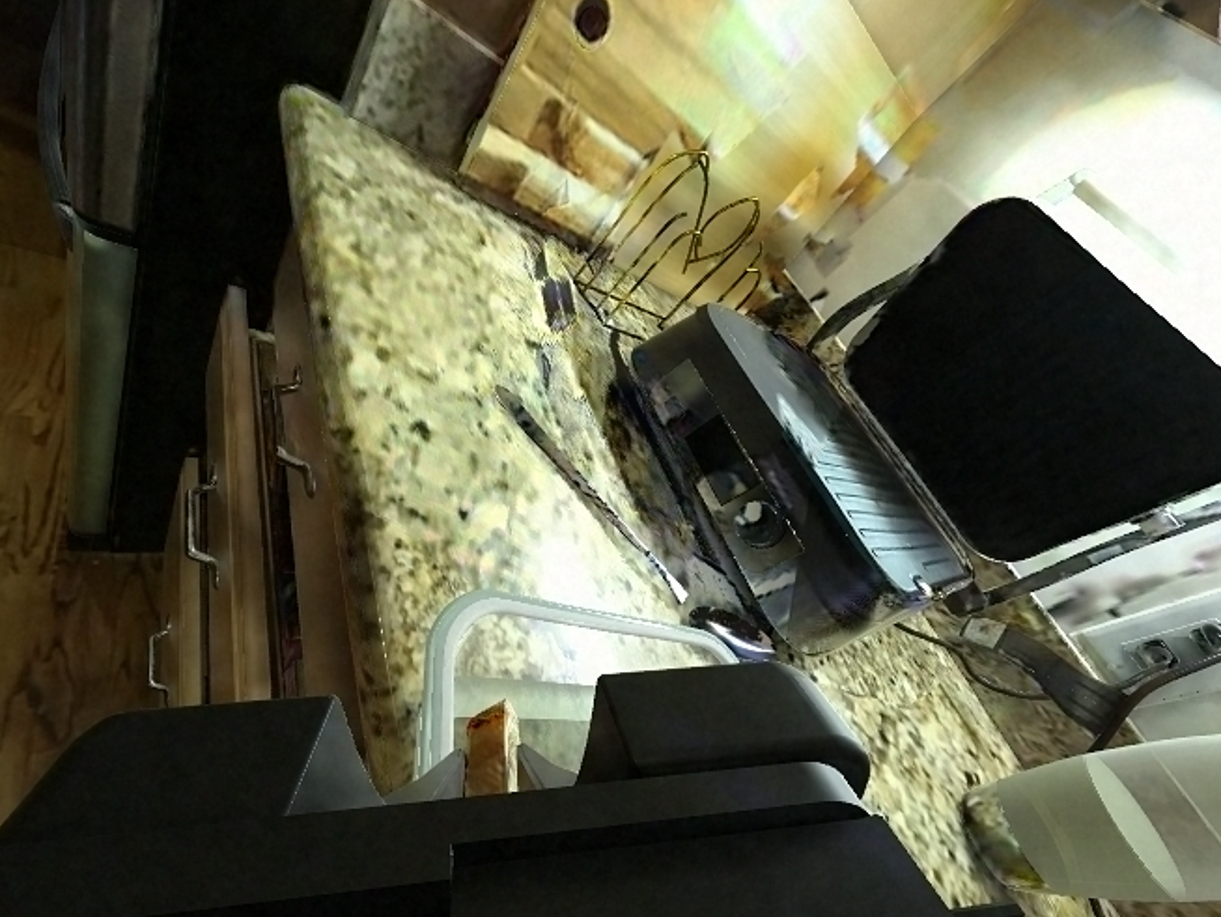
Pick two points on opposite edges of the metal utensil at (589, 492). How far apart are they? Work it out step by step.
True size ≈ 18.7 cm
Opposite edges: (495, 386), (683, 599)
Apparent size = √((683 - 495)² + (599 - 386)²) = 284 px
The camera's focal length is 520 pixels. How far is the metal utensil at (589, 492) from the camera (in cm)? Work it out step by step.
Distance = focal length · true size / apparent size = 520 · 18.7 / 284 = 34.2 cm
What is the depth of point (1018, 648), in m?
0.46
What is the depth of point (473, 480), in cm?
29.8
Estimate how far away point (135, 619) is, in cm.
92.5
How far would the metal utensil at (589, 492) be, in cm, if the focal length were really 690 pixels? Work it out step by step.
Distance = focal length · true size / apparent size = 690 · 18.7 / 284 = 45.4 cm
